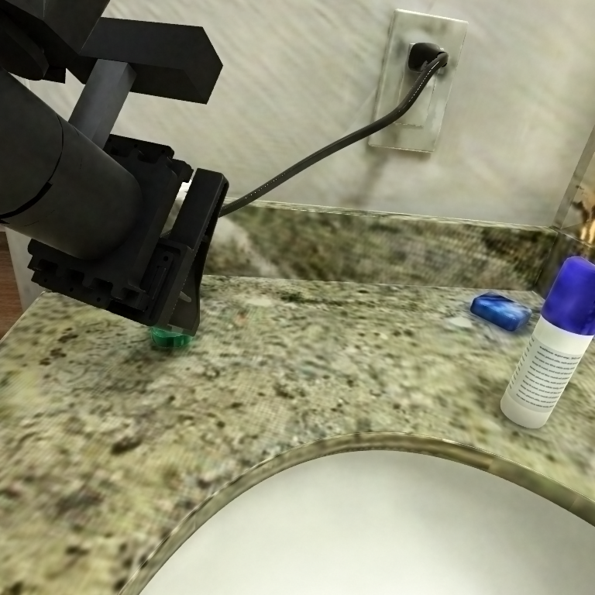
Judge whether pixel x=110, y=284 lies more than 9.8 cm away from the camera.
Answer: yes
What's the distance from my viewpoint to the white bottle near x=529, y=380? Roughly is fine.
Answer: about 28 cm
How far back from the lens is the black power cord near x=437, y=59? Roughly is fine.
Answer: about 32 cm
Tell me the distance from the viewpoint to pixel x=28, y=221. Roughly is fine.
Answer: about 18 cm
